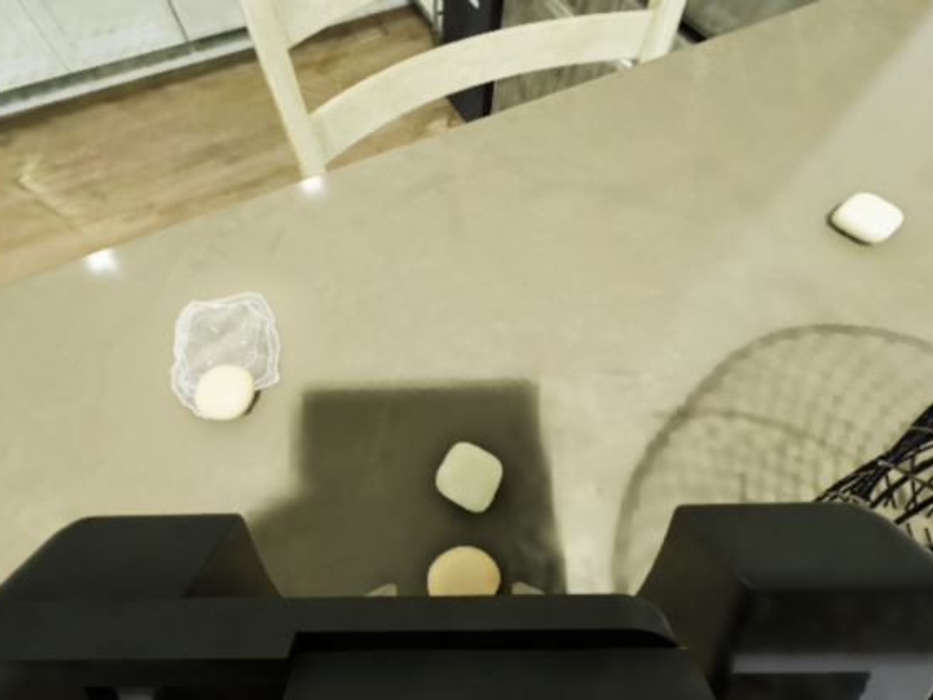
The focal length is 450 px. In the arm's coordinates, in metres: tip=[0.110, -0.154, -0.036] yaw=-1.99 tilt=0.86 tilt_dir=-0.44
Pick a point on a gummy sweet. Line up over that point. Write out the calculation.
Gummy sweet: at (228, 393)
Spot straight below the gripper: (453, 595)
Offset right in the image ≈ -0.089 m
Offset up in the image ≈ 0.073 m
Image right, in the arm's axes = (cos(yaw), sin(yaw)) = (cos(-1.99), sin(-1.99)) = (-0.407, -0.913)
Image up, in the arm's axes = (-sin(yaw), cos(yaw)) = (0.913, -0.407)
Move = offset right * image right + offset up * image up = -0.089 * (-0.407, -0.913) + 0.073 * (0.913, -0.407) = (0.103, 0.052) m
New position = tip + move = (0.110, -0.154) + (0.103, 0.052) = (0.213, -0.102) m
Length of the move = sqrt(0.103^2 + 0.052^2) = 0.115 m
Lined up to begin with (within 0.02 m)? 0.115 >= 0.02, so no
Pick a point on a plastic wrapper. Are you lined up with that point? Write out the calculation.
Plastic wrapper: at (223, 337)
Spot straight below the gripper: (453, 595)
Offset right in the image ≈ -0.098 m
Offset up in the image ≈ 0.103 m
Image right, in the arm's axes = (cos(yaw), sin(yaw)) = (cos(-1.99), sin(-1.99)) = (-0.407, -0.913)
Image up, in the arm's axes = (-sin(yaw), cos(yaw)) = (0.913, -0.407)
Move = offset right * image right + offset up * image up = -0.098 * (-0.407, -0.913) + 0.103 * (0.913, -0.407) = (0.134, 0.048) m
New position = tip + move = (0.110, -0.154) + (0.134, 0.048) = (0.244, -0.106) m
Length of the move = sqrt(0.134^2 + 0.048^2) = 0.142 m
Lined up (within 0.02 m)? 0.142 >= 0.02, so no
